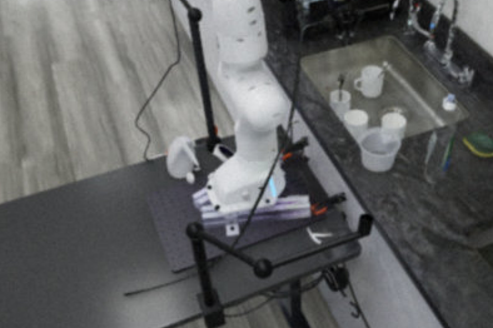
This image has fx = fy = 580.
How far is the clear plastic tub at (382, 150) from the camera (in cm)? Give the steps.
Actual size ≈ 12.8 cm
Opposite edges: (379, 128), (379, 171)
Size in the image = 171 − 128 = 43 px
Depth = focal length × actual size ÷ size in the image = 580 × 12.8 ÷ 43 = 172.7 cm
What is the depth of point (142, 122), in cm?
310.3
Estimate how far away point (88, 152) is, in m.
2.94
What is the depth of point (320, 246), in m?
1.08
